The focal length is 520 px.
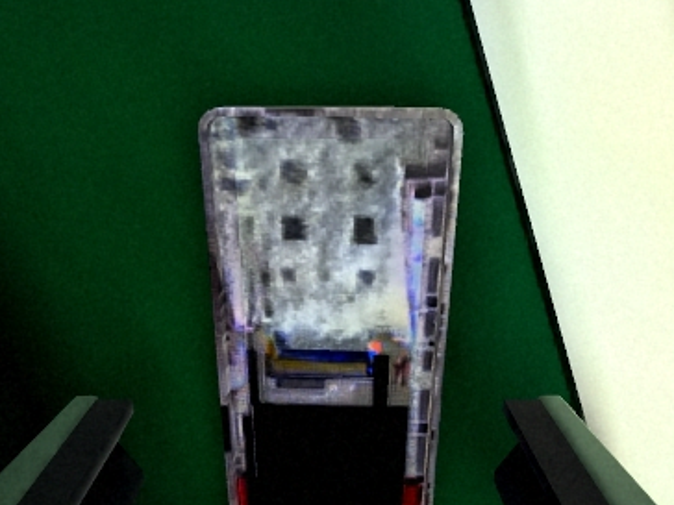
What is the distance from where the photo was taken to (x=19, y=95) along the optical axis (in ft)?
0.406

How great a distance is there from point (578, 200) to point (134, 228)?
0.109 metres

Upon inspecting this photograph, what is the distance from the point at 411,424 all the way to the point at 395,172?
0.222 ft

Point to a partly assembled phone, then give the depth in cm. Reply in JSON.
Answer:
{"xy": [326, 191], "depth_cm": 11.9}

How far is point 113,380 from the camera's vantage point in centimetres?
14.7

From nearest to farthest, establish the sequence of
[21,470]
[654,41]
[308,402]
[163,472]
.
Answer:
[21,470] → [654,41] → [308,402] → [163,472]

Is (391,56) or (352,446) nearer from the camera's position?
(391,56)

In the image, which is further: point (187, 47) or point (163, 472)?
point (163, 472)

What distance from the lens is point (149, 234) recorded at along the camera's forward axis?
0.436ft

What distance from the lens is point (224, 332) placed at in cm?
13.1

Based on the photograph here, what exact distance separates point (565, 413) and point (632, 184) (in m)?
0.055

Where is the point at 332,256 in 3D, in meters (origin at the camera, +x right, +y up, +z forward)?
(-0.001, -0.001, 0.124)

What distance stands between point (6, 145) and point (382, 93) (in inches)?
3.66

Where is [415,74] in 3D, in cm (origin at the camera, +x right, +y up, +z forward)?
(1.8, 4.0, 11.8)

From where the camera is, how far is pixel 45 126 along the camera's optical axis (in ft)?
0.412

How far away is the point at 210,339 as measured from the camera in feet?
0.464

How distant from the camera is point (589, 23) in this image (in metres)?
0.109

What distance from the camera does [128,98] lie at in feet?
0.403
